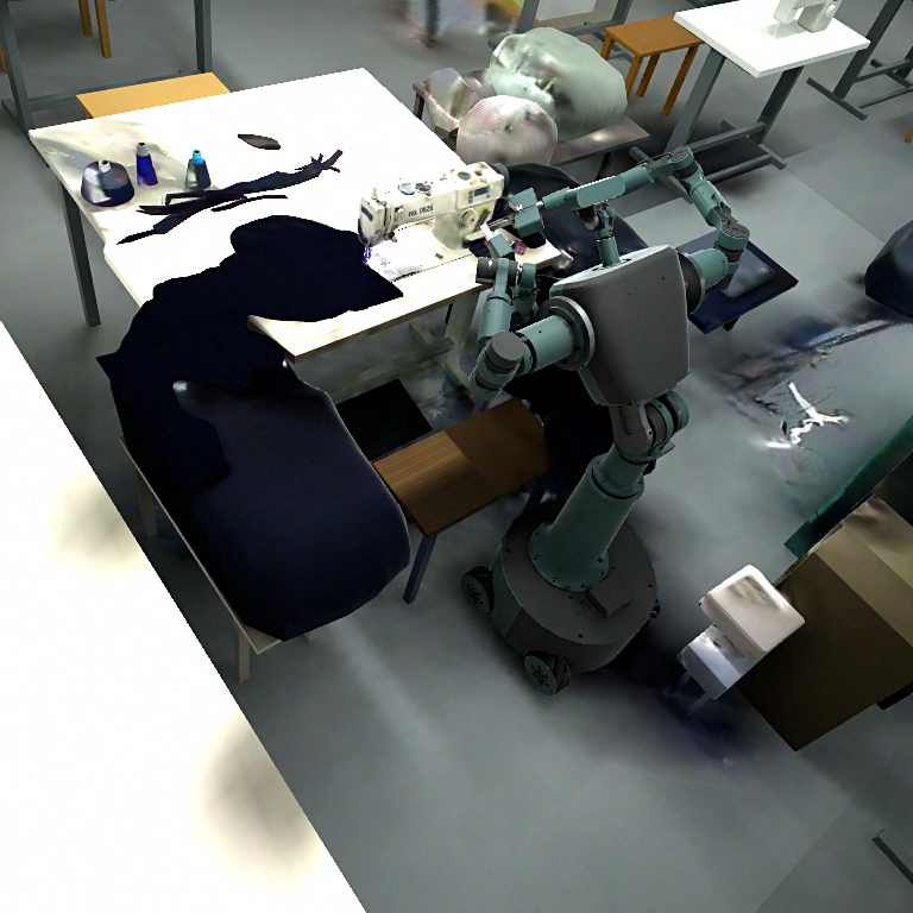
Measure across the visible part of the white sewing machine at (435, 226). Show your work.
Actual size ≈ 26.7 cm
Edges: (420, 178), (447, 262)
Size in pixels = sqrt((447 - 420)^2 + (262 - 178)^2) = 88 px
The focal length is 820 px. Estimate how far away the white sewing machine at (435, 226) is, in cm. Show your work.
Depth = focal length * actual size / size in pixels = 820 * 26.7 / 88 = 248.8 cm
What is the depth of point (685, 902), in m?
2.198
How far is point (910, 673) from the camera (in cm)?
208.1
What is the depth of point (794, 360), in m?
3.690
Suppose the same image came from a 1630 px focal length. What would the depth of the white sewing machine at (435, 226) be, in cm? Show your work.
Depth = focal length * actual size / size in pixels = 1630 * 26.7 / 88 = 494.6 cm
